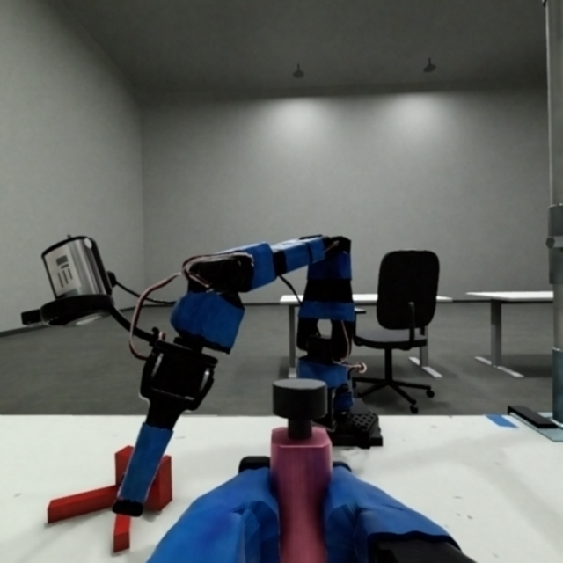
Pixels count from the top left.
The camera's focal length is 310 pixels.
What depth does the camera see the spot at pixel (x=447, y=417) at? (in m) 0.456 m.
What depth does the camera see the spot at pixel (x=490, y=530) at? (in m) 0.255 m.
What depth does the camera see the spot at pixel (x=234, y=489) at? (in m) 0.076 m.
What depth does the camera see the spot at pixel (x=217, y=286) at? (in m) 0.248 m.
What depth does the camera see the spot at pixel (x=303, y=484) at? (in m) 0.079 m.
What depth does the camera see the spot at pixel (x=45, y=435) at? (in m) 0.425 m.
